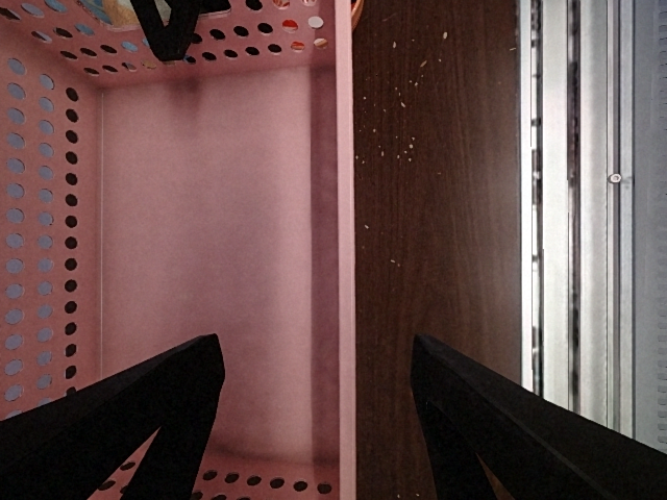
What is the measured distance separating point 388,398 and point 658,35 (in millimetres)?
432

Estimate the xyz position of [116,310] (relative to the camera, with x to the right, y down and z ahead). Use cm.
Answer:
(-16.4, 4.6, 22.5)

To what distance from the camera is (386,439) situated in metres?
0.350

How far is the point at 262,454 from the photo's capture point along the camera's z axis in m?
0.205

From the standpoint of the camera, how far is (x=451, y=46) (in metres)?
0.319

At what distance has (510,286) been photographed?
306 millimetres

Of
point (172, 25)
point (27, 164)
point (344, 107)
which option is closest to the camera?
point (344, 107)

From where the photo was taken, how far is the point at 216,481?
0.604 ft

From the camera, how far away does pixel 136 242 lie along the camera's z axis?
22.4 centimetres

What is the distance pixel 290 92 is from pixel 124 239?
0.163 metres

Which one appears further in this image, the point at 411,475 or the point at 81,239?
the point at 411,475

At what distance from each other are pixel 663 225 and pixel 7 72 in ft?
1.629

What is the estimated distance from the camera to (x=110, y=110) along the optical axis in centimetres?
22.9

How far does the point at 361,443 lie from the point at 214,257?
0.295 metres

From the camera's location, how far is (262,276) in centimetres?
20.8

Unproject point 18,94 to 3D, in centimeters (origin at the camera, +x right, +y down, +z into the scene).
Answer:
(-53.3, -26.4, 50.6)

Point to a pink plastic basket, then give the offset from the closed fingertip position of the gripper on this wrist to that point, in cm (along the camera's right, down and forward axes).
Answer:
[227,202], offset (-7.1, -6.3, 13.4)

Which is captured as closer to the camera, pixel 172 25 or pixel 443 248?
pixel 172 25
